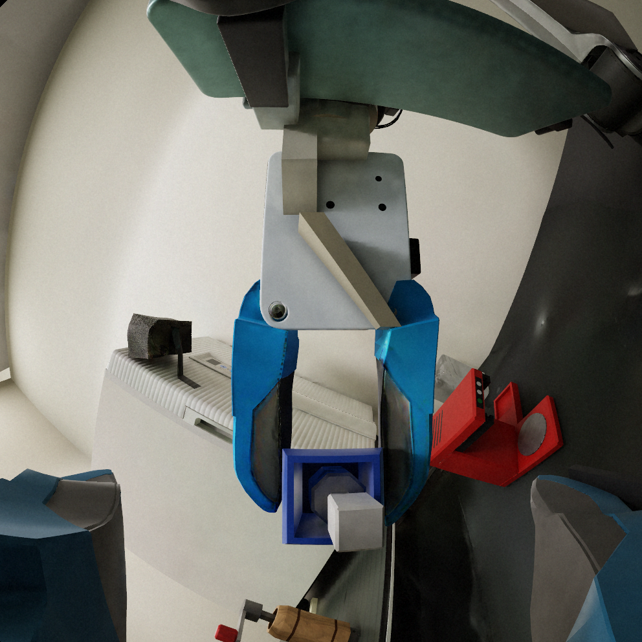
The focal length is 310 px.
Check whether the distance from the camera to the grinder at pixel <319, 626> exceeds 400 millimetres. nope
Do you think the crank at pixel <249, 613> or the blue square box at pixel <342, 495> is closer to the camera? the blue square box
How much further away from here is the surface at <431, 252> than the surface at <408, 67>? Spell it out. five hundred thirty-five millimetres
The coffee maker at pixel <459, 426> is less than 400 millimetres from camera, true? yep
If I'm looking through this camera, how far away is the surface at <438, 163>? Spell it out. five hundred seventy-two millimetres
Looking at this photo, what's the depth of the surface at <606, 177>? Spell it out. three hundred eighteen millimetres
